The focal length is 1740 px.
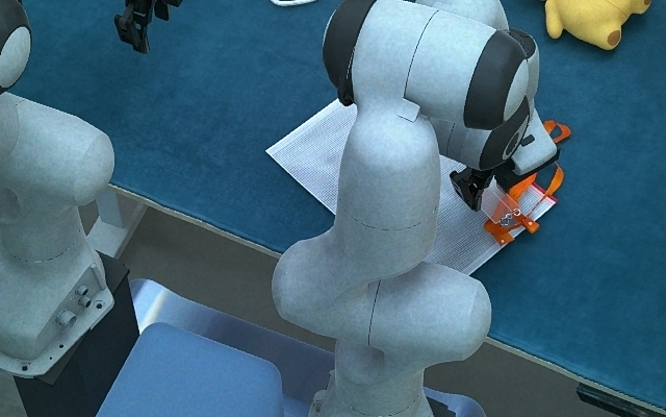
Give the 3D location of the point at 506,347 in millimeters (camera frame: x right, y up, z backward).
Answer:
(237, -190, -2374)

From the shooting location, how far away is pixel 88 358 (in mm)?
2455

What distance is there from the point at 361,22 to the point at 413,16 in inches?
2.12

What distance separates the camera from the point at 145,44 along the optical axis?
7.903 feet

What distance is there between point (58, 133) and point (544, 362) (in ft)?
2.422

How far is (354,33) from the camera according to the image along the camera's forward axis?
1786mm

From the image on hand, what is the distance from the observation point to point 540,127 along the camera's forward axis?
228.4cm

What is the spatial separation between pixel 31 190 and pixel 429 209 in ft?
1.767

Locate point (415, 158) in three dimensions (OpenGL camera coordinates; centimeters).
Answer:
(8.4, 5.0, -177.2)

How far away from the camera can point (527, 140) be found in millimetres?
2272

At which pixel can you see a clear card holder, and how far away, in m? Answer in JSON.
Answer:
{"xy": [492, 196], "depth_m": 2.462}

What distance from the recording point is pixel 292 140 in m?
2.542

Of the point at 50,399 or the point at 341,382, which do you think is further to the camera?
the point at 50,399

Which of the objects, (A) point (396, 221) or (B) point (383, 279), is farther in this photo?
(B) point (383, 279)

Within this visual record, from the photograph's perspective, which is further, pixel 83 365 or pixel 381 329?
pixel 83 365

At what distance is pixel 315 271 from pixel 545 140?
471 millimetres

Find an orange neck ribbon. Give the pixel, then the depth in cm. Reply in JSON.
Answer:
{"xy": [526, 221], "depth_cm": 243.7}

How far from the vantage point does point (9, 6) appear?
179.9cm

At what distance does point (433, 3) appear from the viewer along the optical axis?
1.859 meters
